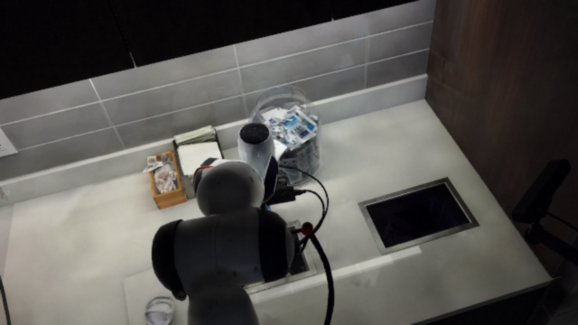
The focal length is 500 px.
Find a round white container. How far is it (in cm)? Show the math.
Position in the image: (162, 305)
Edge pixels: (145, 309), (174, 309)
Span in pixels = 174 - 145 = 29 px
Actual span ~ 7.5 cm
Distance = focal length * actual span / span in pixels = 500 * 7.5 / 29 = 129.3 cm
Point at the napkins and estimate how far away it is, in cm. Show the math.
Position in the image: (191, 137)
Edge pixels: (175, 141), (215, 133)
Span in pixels = sqrt((215 - 175)**2 + (141 - 133)**2) = 41 px
Actual span ~ 12.7 cm
Distance = focal length * actual span / span in pixels = 500 * 12.7 / 41 = 154.9 cm
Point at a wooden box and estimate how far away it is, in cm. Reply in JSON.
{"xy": [162, 200], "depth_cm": 150.1}
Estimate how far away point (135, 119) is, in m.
1.50
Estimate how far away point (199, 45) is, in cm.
100.1
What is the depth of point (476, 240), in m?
1.35
